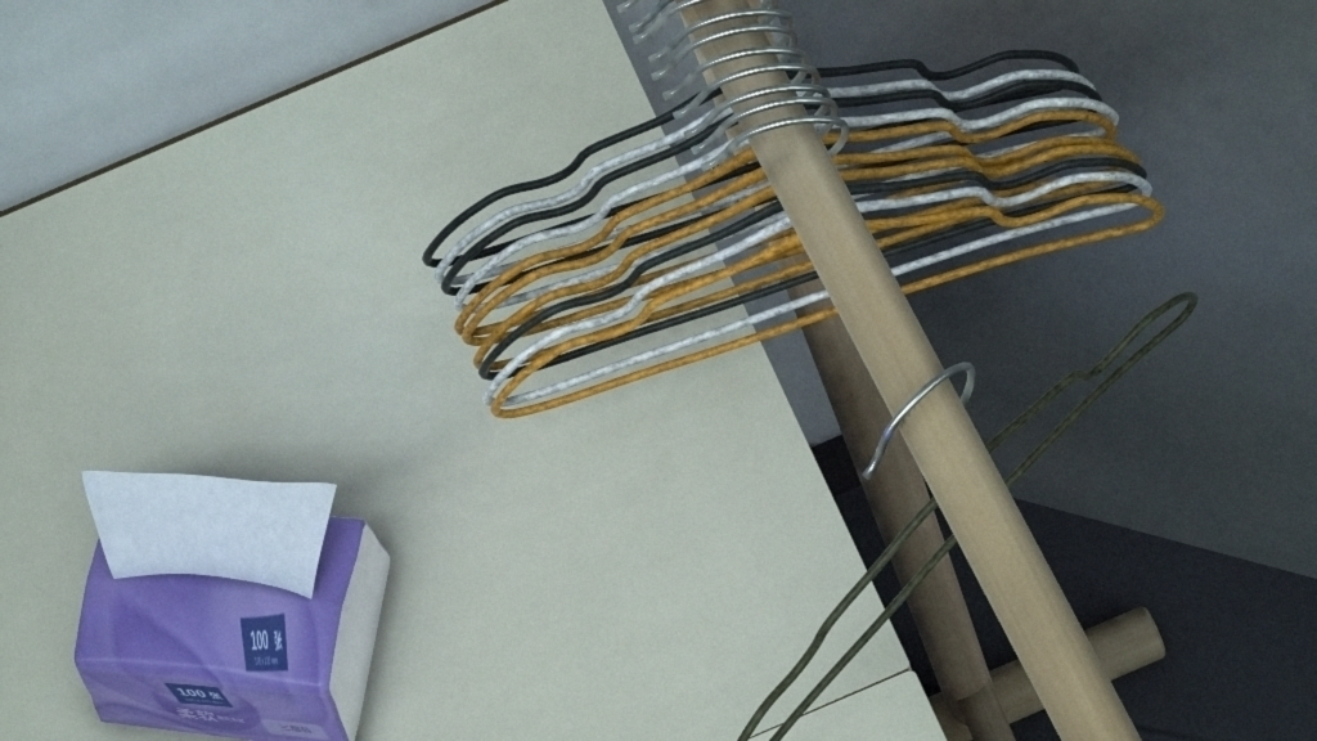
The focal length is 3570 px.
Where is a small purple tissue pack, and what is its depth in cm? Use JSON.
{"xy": [201, 655], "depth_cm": 156.7}
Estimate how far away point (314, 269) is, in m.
1.70
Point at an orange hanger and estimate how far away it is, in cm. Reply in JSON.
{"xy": [756, 257], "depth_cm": 140.9}
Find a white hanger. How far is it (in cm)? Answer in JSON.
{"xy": [526, 354], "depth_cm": 145.5}
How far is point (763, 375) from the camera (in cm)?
164.4
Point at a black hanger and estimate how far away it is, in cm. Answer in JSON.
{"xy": [615, 290], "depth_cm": 145.4}
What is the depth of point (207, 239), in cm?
171.5
